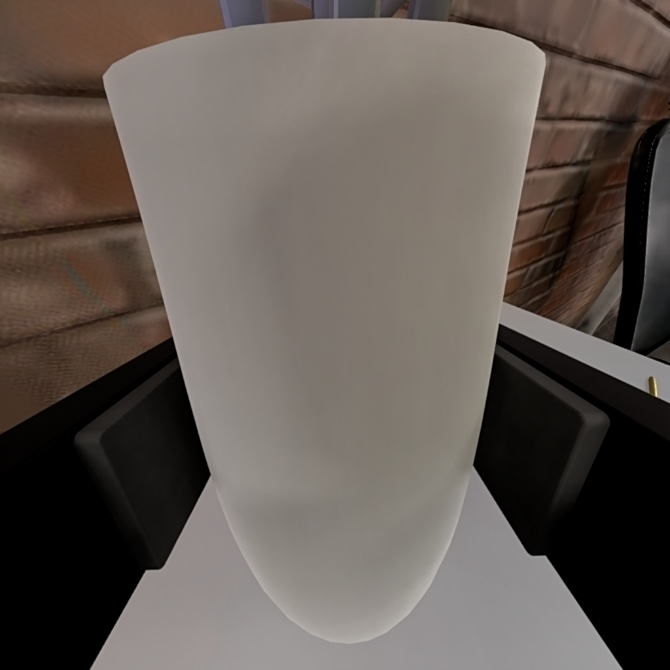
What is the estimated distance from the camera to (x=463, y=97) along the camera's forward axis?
0.016m

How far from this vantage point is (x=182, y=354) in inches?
1.24

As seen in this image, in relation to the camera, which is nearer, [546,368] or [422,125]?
[422,125]

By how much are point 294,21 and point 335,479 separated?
0.038 meters

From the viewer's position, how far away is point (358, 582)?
1.74 inches

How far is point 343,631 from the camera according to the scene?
62 mm

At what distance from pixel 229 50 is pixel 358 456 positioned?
0.035 meters

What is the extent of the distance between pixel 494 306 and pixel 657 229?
79.1 cm

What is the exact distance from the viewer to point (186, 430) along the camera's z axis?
0.046m

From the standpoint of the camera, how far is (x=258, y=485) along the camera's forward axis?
34mm

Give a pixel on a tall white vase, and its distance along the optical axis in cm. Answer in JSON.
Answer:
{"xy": [383, 169], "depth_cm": 1.7}

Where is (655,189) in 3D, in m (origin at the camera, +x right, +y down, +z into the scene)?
(0.561, -0.255, 0.434)

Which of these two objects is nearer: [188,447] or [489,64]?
[489,64]

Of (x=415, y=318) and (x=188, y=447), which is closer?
(x=415, y=318)

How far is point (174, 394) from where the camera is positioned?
0.141ft

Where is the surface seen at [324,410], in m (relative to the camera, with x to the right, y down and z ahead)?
(-0.001, 0.008, 0.025)

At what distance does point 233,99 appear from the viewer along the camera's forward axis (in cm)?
1.5

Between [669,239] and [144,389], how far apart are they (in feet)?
3.000
